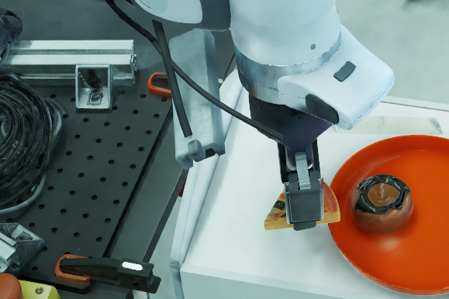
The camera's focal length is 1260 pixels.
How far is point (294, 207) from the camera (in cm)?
106.8
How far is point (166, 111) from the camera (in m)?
1.433
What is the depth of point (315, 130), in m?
1.047
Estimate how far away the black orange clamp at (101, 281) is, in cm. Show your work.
Physical size ≈ 10.6 cm
Opposite edges: (57, 278), (158, 285)
Size in pixels = √((158 − 57)² + (285 − 278)²) = 101 px
Distance from the camera = focal length × physical size ÷ size in pixels = 1260 × 10.6 ÷ 101 = 132.2 cm
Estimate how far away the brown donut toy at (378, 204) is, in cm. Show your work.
Physical size ≈ 6.0 cm
Opposite edges: (349, 204), (413, 204)
Size in pixels = 413 − 349 = 64 px
Distance from the camera = focal length × physical size ÷ size in pixels = 1260 × 6.0 ÷ 64 = 118.1 cm
